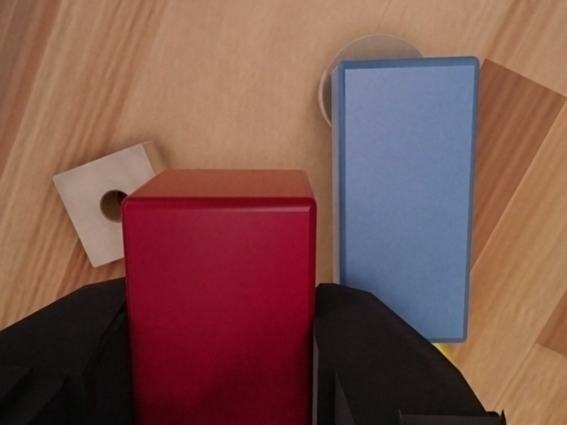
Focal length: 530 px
Q: depth from camera for the blue block at column 402, row 249
In inches, please.
A: 4.3 inches
Q: Depth of the spot at column 486, row 218 from the viewer in inches?
A: 6.5 inches
Q: which one closer to camera, the spot at column 390, row 68 or the spot at column 55, row 263?
A: the spot at column 390, row 68
Q: Which is further off, the spot at column 442, row 140 or the spot at column 469, row 348?
A: the spot at column 469, row 348
Q: how far apart the spot at column 442, row 140 and the blue block at column 402, row 249
In inches, please.
A: 0.9 inches
Q: Please tell me the depth of the spot at column 287, row 127 as seen from the camera. In inches, please.
A: 6.4 inches
Q: depth from camera for the spot at column 511, row 381
In inches, please.
A: 6.9 inches
